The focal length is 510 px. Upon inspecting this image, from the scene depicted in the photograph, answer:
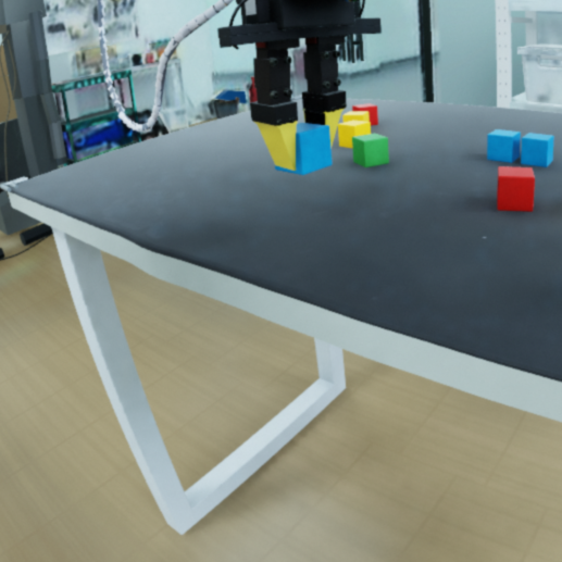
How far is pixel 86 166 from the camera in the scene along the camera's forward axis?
27.94 inches

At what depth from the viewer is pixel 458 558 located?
2.784 ft

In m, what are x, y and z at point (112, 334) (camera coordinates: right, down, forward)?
(-0.266, 0.087, 0.776)

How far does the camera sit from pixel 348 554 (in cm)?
90.7

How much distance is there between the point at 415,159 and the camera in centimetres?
54.6

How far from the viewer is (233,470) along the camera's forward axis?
109.0cm

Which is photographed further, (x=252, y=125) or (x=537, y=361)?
(x=252, y=125)

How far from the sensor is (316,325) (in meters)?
0.31

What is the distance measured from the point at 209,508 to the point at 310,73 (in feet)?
3.19

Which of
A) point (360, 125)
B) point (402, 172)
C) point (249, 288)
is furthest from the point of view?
point (360, 125)

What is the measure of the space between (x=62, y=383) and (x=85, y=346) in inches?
8.14

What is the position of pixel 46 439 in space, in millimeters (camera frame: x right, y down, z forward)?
(-662, 449, 1289)

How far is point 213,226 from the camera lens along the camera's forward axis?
42.7 centimetres

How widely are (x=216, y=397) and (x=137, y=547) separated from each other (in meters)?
0.51

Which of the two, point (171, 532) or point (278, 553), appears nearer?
point (278, 553)

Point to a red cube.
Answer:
[516, 195]

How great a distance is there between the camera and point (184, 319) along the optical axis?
1799 millimetres

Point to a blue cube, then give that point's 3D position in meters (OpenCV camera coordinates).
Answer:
(307,134), at (0.017, -0.099, 0.334)

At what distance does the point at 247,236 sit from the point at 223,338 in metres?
1.29
